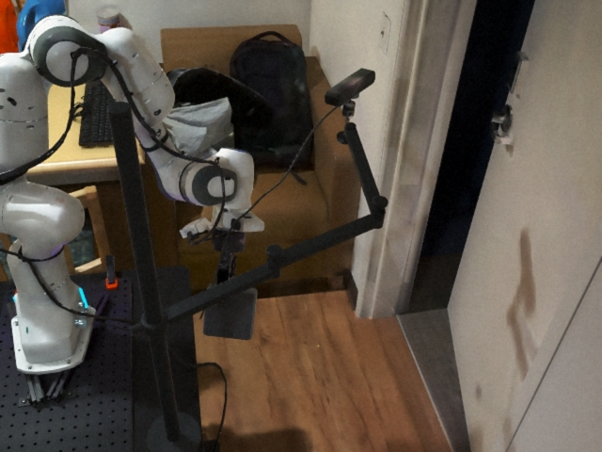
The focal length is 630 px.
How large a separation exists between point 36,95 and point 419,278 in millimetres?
1929

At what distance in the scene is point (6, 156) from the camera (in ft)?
3.79

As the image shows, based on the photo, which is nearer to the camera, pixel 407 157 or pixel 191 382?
pixel 191 382

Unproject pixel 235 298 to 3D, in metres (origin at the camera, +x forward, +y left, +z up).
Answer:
(1.471, 0.152, -0.167)

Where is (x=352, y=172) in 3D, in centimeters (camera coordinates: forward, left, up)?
(223.5, -18.1, 18.8)

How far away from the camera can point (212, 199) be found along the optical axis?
135.2 centimetres

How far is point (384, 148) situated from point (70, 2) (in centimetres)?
144.5

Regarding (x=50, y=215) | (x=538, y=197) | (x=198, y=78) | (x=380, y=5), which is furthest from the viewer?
(x=198, y=78)

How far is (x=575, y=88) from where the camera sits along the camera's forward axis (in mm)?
1435

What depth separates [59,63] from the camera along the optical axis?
1068mm

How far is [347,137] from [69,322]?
28.75 inches

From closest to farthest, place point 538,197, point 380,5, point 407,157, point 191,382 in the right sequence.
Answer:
point 191,382 < point 538,197 < point 380,5 < point 407,157

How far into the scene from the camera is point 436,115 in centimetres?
193.9

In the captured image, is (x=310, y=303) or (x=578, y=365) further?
(x=310, y=303)

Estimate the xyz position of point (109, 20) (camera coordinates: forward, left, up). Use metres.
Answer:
(2.503, 0.757, 0.813)

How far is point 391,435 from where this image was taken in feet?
7.10

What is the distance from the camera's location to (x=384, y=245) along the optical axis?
227.9 centimetres

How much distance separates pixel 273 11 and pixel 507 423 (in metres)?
1.98

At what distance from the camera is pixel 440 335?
8.200ft

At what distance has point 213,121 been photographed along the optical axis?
2.26 meters

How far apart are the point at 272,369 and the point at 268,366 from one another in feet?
0.06

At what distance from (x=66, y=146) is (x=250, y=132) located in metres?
0.67

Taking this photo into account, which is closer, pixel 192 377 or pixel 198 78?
pixel 192 377
